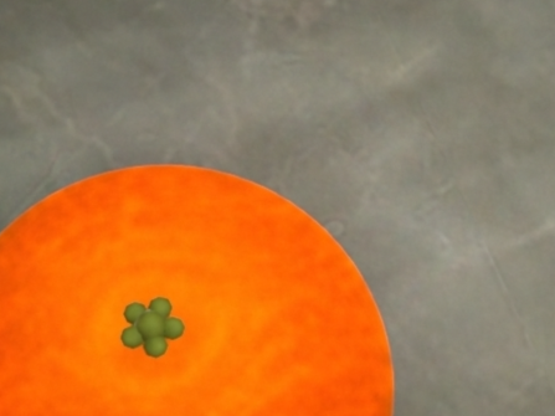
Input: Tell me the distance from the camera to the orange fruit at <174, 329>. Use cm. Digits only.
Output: 30.5
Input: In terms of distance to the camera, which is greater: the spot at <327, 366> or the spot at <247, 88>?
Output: spot at <247, 88>
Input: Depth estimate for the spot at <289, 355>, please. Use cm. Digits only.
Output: 30.8
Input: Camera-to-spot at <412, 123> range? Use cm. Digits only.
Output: 39.3
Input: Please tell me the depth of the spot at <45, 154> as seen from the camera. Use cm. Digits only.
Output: 39.1
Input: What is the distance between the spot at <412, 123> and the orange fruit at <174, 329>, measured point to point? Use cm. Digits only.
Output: 10.3
